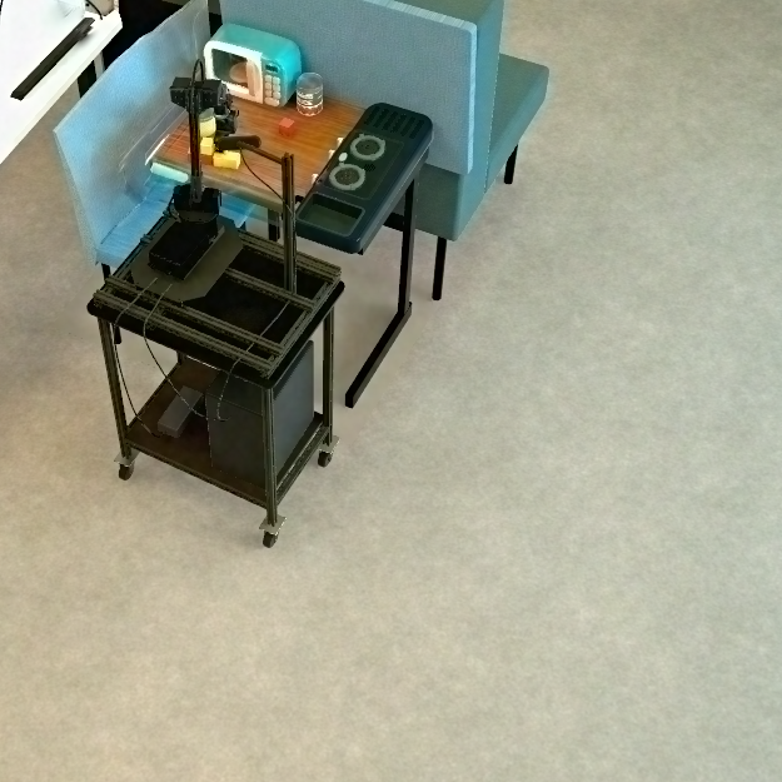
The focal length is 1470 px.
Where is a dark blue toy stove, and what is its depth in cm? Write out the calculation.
Location: (394, 145)
Edge pixels: (331, 156), (395, 197)
Apparent size = sqrt((395 - 331)^2 + (197 - 156)^2) = 76 px
Physical size: about 18.7 cm
Depth = focal length * physical size / apparent size = 1470 * 18.7 / 76 = 361.7 cm
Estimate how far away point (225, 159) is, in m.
3.569
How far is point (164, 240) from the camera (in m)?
3.342
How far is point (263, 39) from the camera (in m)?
3.631
